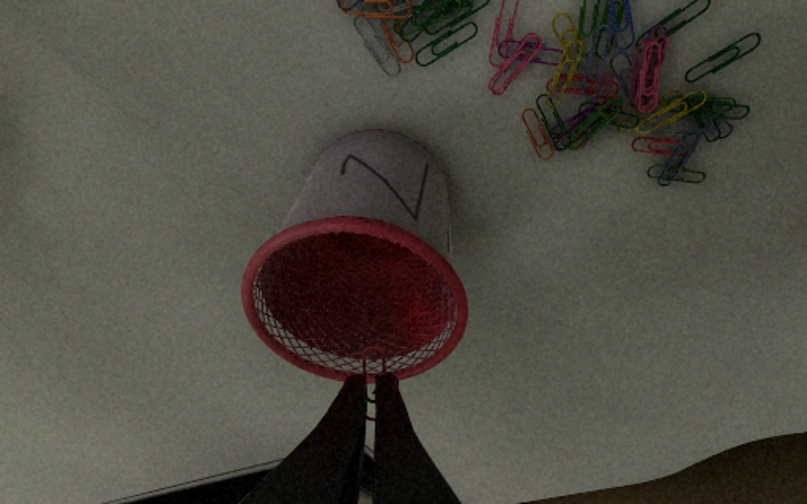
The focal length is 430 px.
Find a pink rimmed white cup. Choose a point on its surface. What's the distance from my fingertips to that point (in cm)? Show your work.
Where the fingertips would meet: pixel (373, 386), depth ≈ 13.9 cm
Pink rimmed white cup: pixel (388, 246), depth ≈ 26.7 cm
Ahead = object depth - fingertip depth = 26.7 - 13.9 = 12.8 cm
Right of the fingertips ≈ 0.0 cm
Down from the fingertips ≈ -4.7 cm
Straight-line distance = √(ahead² + right² + down²) = √(12.8² + 0.0² + (-4.7)²) = 13.6 cm
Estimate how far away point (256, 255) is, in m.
0.16
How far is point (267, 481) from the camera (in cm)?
8.4
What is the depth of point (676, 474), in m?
0.46
